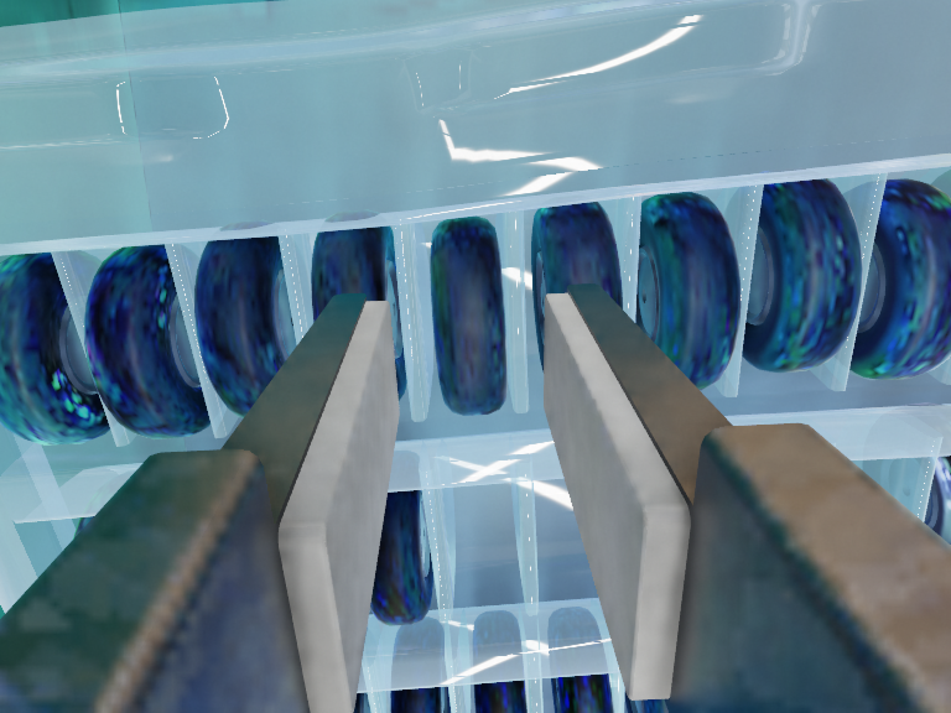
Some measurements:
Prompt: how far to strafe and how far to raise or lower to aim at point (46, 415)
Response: left 85 millimetres; down 27 millimetres

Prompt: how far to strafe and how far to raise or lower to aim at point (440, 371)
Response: left 5 millimetres; down 19 millimetres

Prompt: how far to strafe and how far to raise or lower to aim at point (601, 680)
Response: right 36 millimetres; down 114 millimetres

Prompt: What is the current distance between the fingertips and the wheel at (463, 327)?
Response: about 34 millimetres

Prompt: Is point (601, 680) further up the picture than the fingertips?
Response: no

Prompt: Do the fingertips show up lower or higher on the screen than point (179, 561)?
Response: higher

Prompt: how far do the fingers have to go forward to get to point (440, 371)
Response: about 36 millimetres

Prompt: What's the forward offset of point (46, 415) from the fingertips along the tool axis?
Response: about 37 millimetres

